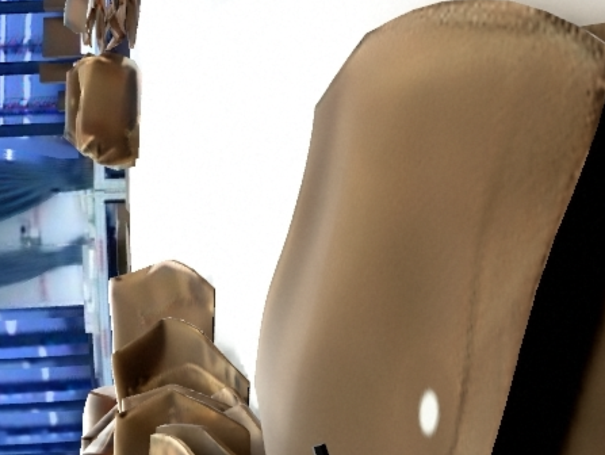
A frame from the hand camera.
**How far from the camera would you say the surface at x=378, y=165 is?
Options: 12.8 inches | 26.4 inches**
12.8 inches

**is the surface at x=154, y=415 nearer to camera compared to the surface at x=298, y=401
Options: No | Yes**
No

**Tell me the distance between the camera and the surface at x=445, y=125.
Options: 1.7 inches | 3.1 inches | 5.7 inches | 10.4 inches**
10.4 inches

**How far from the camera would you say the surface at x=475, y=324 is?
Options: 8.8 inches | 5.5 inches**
8.8 inches

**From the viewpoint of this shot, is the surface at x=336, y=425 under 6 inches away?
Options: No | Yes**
No

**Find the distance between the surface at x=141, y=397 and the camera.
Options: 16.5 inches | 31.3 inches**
31.3 inches

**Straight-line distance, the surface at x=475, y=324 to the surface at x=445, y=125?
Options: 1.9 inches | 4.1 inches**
4.1 inches

